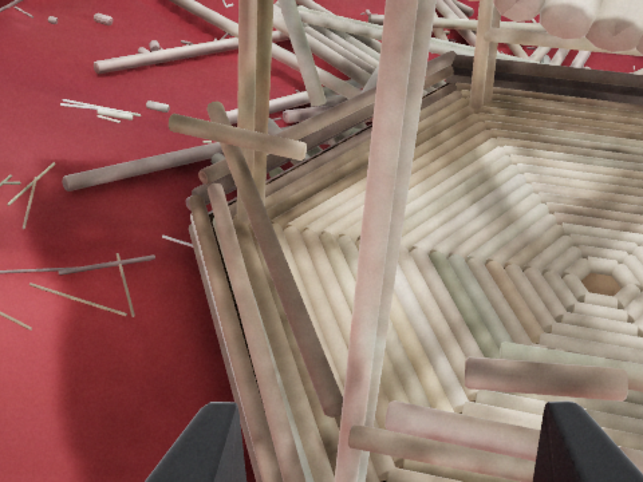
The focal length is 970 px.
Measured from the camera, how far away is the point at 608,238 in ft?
0.912

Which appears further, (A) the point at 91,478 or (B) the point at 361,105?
(B) the point at 361,105

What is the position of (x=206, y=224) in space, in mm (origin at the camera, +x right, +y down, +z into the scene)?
(-32, -5, 272)

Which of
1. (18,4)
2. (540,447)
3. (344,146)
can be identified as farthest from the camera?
(18,4)

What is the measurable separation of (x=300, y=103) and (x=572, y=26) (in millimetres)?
287

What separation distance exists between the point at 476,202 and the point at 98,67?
0.163 meters

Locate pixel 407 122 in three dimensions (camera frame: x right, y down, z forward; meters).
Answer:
(0.013, -0.018, 0.151)

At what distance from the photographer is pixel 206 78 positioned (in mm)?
389

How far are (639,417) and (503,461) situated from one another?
0.065 m

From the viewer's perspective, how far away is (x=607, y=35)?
0.097 meters

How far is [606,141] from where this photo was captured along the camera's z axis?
317mm

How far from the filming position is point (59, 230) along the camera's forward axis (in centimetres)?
28.9

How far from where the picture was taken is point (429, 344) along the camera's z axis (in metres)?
0.243

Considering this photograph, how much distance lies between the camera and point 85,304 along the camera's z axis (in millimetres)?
264

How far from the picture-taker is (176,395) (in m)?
0.242

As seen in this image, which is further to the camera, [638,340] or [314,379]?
[638,340]

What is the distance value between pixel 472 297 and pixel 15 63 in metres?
0.208
